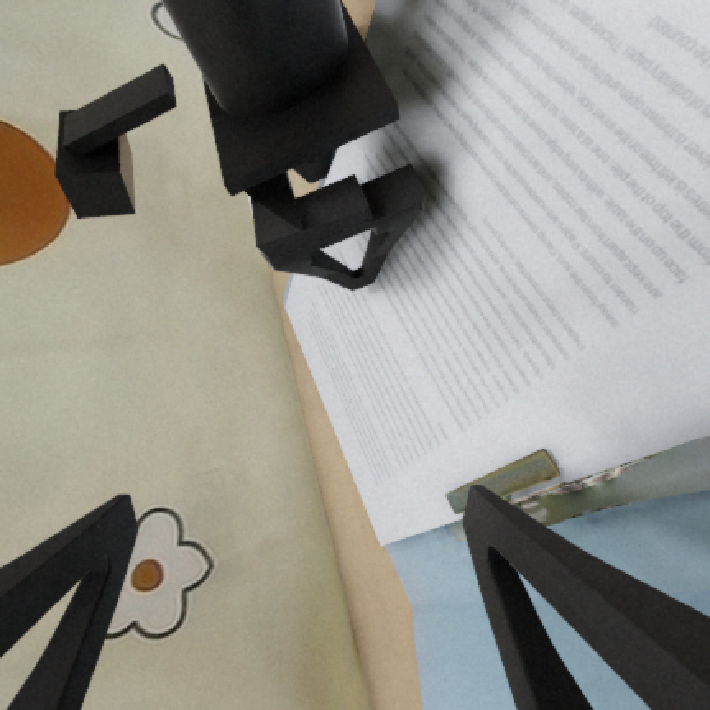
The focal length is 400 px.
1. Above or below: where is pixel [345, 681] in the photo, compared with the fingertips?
below
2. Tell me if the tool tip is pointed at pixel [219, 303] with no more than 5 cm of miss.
no
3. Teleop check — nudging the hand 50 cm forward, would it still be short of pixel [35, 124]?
no
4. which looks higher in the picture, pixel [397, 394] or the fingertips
pixel [397, 394]
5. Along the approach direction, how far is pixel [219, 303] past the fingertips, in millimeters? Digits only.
292
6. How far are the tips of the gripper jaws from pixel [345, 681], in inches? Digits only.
13.9
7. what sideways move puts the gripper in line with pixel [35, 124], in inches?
left: 9.0
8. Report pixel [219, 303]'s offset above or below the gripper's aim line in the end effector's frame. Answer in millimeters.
down: 32
